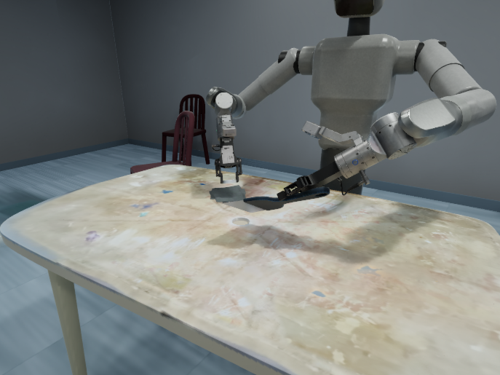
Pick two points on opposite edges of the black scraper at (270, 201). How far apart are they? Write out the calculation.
Actual span ~ 23.1 cm
Edge pixels: (235, 207), (329, 193)
Apparent span = sqrt((329 - 235)**2 + (207 - 193)**2) = 95 px
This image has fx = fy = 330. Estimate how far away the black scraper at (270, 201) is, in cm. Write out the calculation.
Depth = focal length * actual span / apparent span = 330 * 23.1 / 95 = 80.2 cm
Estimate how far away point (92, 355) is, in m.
1.42
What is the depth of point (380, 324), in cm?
55.9
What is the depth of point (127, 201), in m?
1.11
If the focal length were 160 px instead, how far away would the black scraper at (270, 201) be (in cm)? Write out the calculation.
Depth = focal length * actual span / apparent span = 160 * 23.1 / 95 = 38.9 cm
